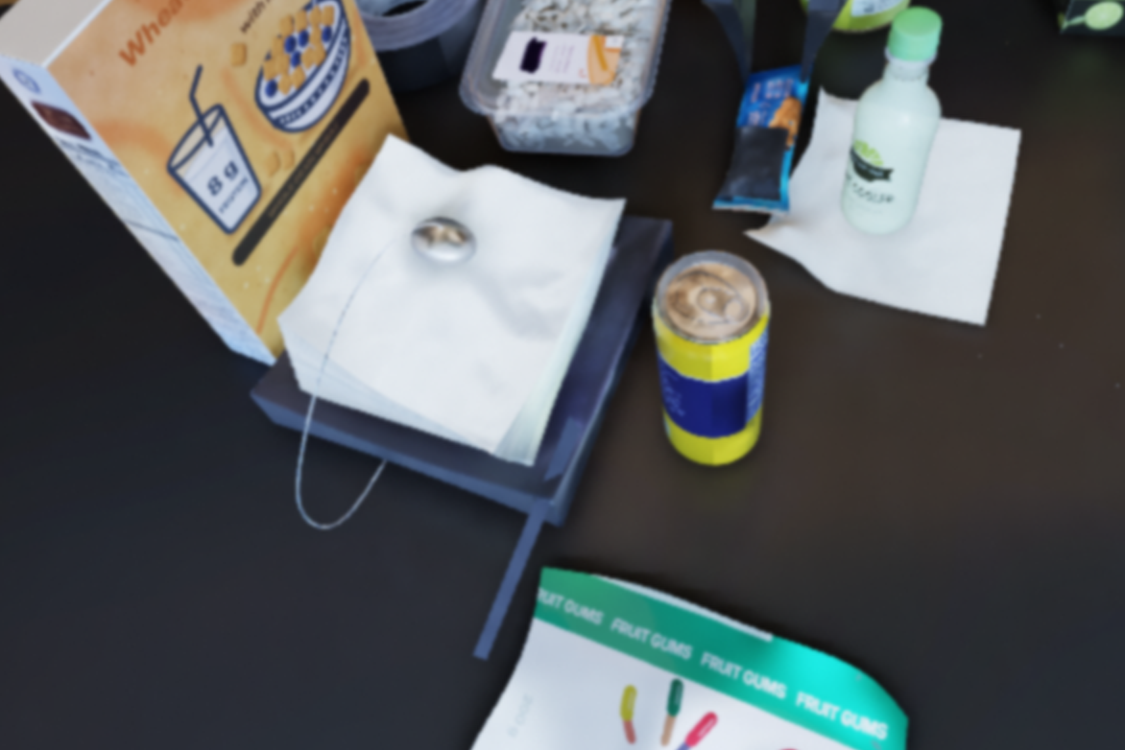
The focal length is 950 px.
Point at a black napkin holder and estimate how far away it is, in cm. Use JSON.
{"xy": [282, 400], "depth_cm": 59.8}
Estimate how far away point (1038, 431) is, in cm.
54.3
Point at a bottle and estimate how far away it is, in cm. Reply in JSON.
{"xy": [883, 122], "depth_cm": 55.1}
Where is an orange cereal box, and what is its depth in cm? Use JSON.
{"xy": [172, 59], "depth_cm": 48.9}
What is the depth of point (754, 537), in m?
0.538
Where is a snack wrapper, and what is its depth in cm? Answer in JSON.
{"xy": [769, 153], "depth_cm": 67.2}
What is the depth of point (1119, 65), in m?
0.676
